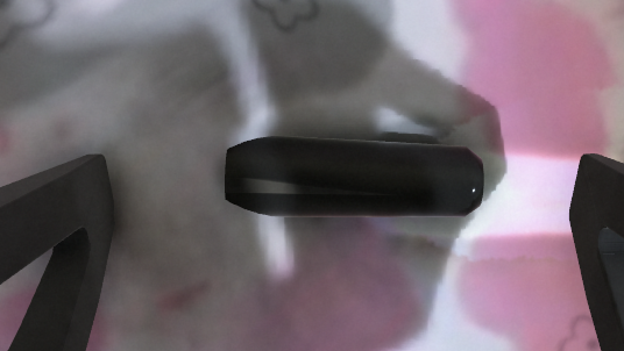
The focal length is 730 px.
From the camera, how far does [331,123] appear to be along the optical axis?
151 millimetres

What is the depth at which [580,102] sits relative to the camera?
147mm

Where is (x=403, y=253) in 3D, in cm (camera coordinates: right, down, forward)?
(2.0, 1.7, 15.7)

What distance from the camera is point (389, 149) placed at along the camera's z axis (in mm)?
143

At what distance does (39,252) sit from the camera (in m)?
0.105

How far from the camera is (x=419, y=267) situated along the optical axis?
15.7cm

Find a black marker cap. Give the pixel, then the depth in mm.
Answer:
(374, 178), 140 mm

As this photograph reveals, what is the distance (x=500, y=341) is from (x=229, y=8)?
9.1 centimetres

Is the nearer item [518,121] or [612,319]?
[612,319]

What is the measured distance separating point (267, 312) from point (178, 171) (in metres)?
0.033

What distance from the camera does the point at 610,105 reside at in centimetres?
14.7

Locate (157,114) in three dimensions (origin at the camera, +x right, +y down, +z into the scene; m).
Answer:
(-0.029, -0.011, 0.137)

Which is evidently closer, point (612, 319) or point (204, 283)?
point (612, 319)

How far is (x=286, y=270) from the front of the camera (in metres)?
0.148

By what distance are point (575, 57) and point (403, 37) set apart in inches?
1.37

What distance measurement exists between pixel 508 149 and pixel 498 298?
0.108 feet

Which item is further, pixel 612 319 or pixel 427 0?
pixel 427 0

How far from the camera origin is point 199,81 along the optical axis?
0.459 feet
